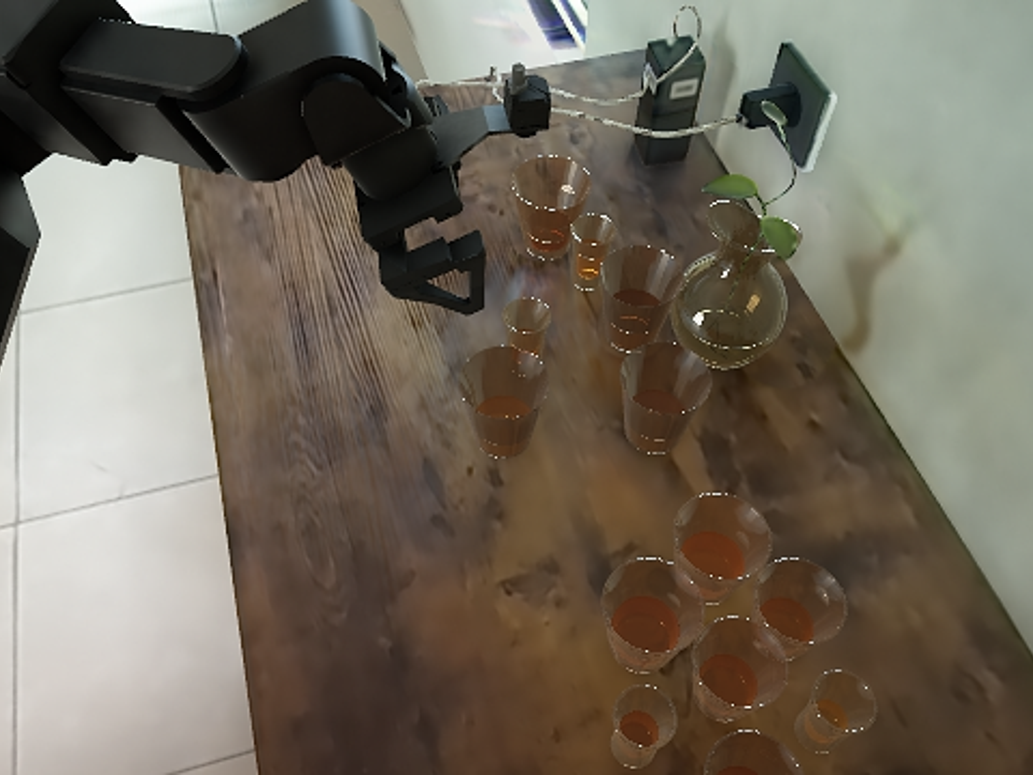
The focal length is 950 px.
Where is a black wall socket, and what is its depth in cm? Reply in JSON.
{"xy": [805, 136], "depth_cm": 89.2}
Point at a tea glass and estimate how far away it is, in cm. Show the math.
Pixel: (728, 685)
Endpoints: (712, 621), (756, 710)
Span in the image = sqrt((756 - 712)^2 + (710 - 621)^2) = 99 px
True span ≈ 6.7 cm
Depth = focal length * true span / span in the image = 950 * 6.7 / 99 = 64.3 cm
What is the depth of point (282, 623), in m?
0.765
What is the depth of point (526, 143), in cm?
111.3
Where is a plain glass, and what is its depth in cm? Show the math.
Pixel: (627, 276)
Endpoints: (602, 302), (677, 293)
Span in the image = sqrt((677 - 602)^2 + (302 - 293)^2) = 76 px
True span ≈ 7.4 cm
Depth = focal length * true span / span in the image = 950 * 7.4 / 76 = 92.5 cm
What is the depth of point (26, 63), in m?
0.578
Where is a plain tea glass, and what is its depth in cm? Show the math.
Pixel: (502, 384)
Endpoints: (503, 347), (503, 458)
Span in the image = 458 - 347 = 111 px
True span ≈ 9.9 cm
Depth = focal length * true span / span in the image = 950 * 9.9 / 111 = 84.7 cm
